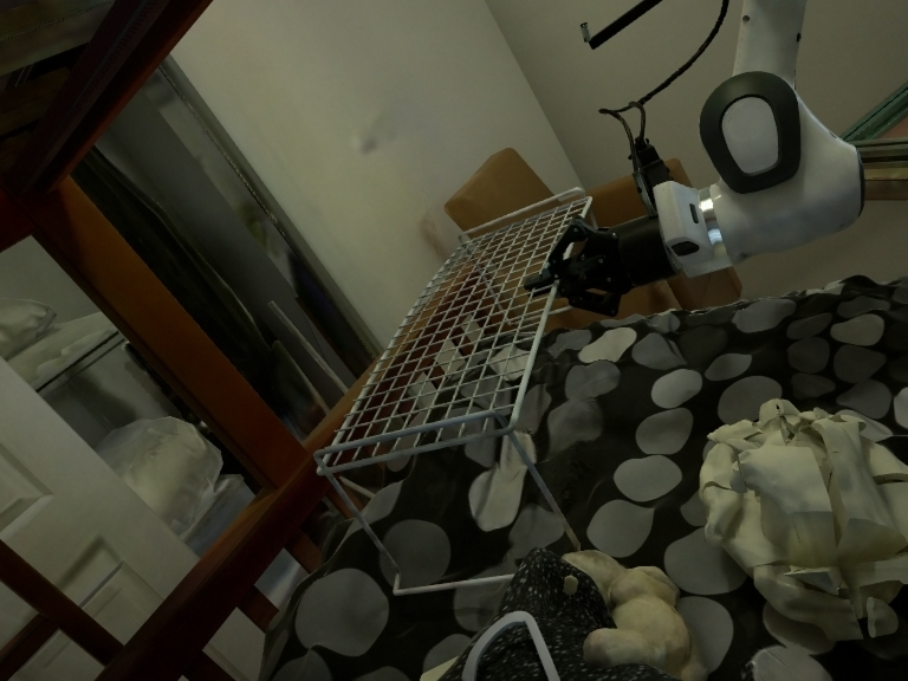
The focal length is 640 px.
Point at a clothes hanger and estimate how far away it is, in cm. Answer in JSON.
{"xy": [481, 644], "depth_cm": 51.0}
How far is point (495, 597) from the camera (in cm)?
70.5
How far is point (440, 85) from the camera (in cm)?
254.1
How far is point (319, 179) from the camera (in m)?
2.06
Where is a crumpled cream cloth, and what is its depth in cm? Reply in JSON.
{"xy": [812, 510], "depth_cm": 47.0}
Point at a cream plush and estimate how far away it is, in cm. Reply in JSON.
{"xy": [676, 653], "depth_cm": 50.3}
